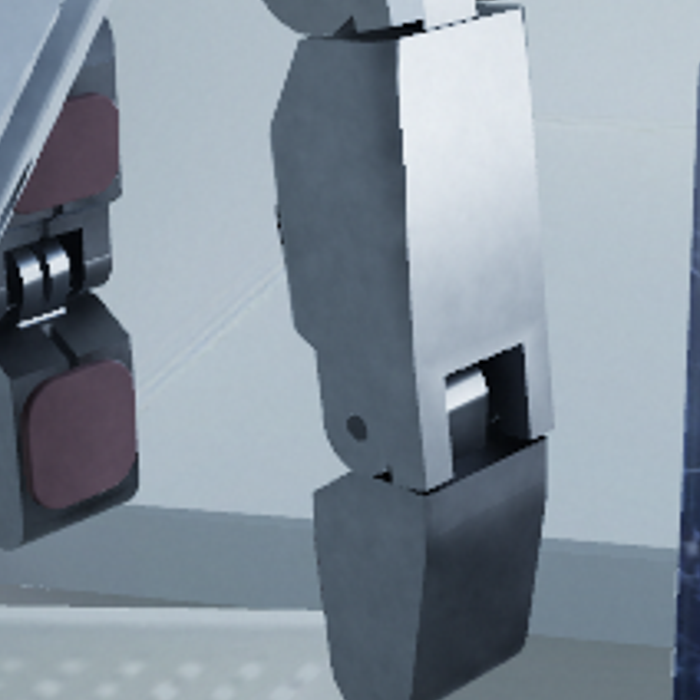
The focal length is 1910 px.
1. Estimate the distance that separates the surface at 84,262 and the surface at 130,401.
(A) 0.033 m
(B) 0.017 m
A
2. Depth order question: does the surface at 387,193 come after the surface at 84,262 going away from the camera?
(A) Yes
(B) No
B
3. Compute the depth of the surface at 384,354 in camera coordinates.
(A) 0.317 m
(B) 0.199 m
A
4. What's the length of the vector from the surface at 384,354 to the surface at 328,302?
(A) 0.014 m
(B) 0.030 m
A
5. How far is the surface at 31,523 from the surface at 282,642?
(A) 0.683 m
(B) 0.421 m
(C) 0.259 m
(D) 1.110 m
B
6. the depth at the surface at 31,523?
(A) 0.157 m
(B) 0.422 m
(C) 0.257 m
B
